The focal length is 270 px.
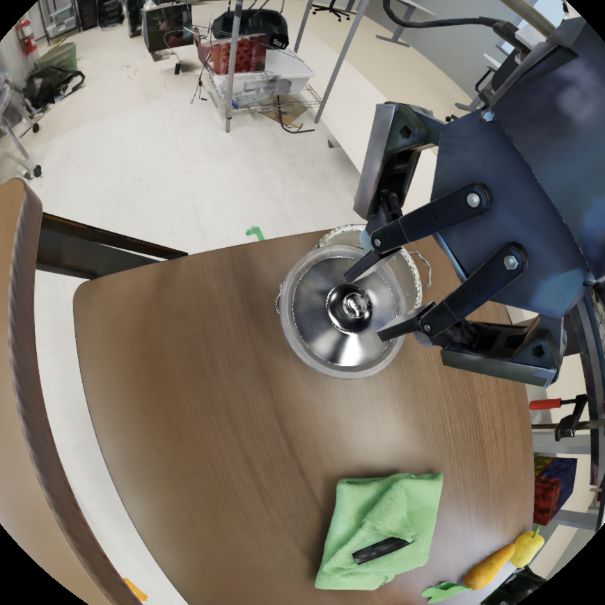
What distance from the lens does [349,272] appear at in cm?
15.9

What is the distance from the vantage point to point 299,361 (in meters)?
0.202

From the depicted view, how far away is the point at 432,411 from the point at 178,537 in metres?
0.250

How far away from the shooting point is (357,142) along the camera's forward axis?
1.300 m

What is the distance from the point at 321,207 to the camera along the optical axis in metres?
1.108

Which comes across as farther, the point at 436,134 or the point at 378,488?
the point at 378,488

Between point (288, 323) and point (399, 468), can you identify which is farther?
point (399, 468)

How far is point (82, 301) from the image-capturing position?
168 millimetres

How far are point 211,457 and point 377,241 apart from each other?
0.184 meters

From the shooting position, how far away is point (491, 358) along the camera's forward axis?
93mm

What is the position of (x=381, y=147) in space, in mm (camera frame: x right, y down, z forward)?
(34, -64, 95)

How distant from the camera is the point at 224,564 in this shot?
0.141 metres

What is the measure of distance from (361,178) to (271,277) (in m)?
0.119

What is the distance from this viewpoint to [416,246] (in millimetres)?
258

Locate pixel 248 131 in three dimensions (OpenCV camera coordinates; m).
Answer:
(-0.278, -0.859, 1.135)

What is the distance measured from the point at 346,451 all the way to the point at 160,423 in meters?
0.145

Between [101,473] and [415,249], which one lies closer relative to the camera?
[415,249]
